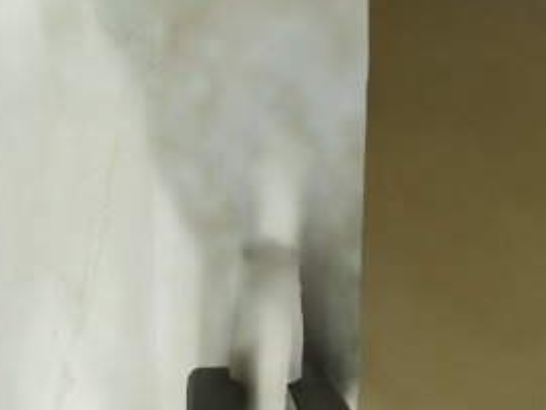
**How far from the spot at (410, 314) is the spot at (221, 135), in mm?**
Close to 251 millimeters.

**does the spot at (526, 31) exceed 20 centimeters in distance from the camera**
yes

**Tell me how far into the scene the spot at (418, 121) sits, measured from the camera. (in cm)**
It's about 30.1 centimeters away.

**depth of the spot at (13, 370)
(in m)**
0.220 meters or so.

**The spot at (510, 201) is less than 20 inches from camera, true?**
yes

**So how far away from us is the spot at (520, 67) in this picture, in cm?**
The spot at (520, 67) sits about 25.6 centimeters away.

